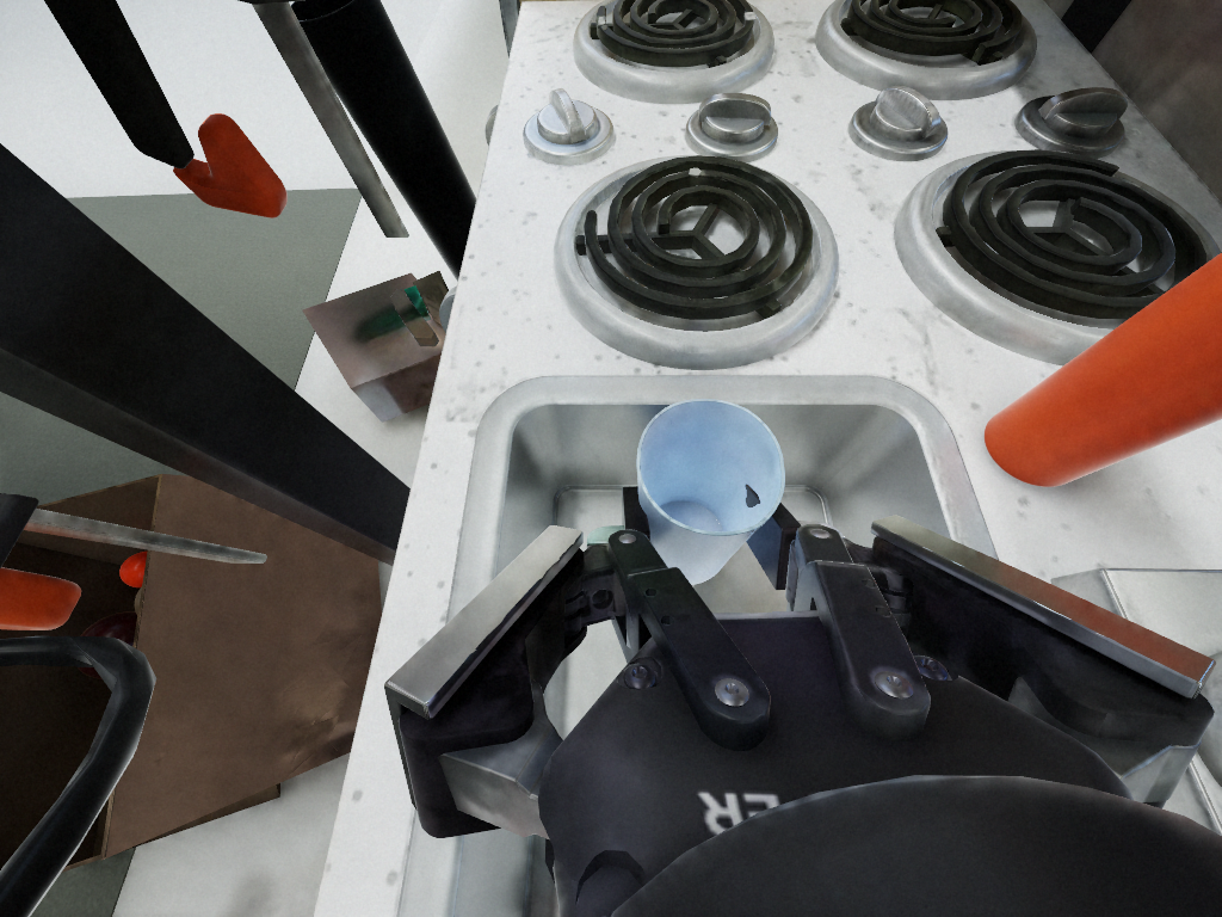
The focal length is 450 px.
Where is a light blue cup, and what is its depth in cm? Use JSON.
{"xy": [703, 443], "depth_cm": 16.5}
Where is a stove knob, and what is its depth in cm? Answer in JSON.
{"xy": [567, 123], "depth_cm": 24.4}
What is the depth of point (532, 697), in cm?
7.7
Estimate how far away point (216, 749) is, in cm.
47.5
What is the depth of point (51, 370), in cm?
20.4
